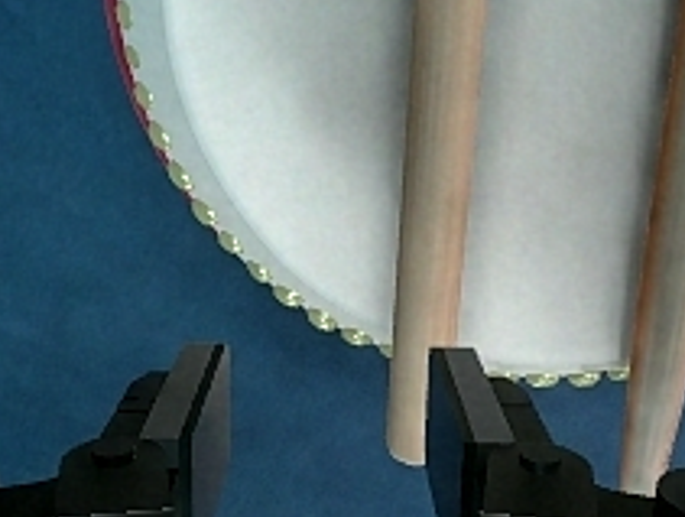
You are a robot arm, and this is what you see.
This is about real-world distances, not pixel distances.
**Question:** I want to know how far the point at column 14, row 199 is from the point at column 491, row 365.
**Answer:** Roughly 8.1 inches.

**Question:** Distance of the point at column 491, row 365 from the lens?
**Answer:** Roughly 10.1 inches.

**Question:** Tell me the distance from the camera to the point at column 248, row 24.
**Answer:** Roughly 8.6 inches.

